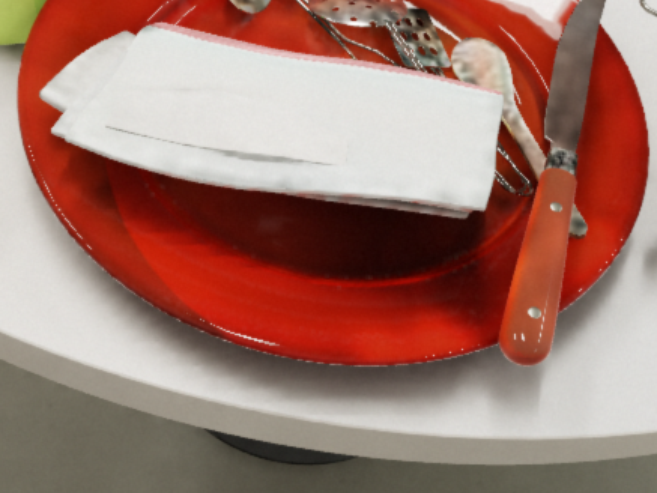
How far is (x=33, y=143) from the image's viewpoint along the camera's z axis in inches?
12.78

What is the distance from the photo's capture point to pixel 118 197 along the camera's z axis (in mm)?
323

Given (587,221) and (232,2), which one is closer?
(587,221)

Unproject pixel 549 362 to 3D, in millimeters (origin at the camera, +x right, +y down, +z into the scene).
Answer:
(84, 44, 324)

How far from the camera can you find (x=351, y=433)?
0.304m

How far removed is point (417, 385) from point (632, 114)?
156mm

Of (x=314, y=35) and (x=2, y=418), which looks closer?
(x=314, y=35)

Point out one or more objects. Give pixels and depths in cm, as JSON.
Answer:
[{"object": "red handled utensil", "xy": [541, 251], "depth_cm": 31.0}, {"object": "white cloth", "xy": [167, 119], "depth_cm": 31.3}]

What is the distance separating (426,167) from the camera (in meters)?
0.312

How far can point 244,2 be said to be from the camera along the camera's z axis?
40.5 cm

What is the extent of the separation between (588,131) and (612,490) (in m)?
0.832

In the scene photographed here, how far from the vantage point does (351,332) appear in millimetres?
297

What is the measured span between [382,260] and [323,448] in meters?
0.076

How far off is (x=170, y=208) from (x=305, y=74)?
7.5 centimetres

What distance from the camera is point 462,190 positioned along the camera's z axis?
0.308 m

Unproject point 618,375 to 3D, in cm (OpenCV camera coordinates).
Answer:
(11.1, 4.9, 32.5)

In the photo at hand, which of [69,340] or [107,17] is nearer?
[69,340]

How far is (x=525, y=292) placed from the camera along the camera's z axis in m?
0.299
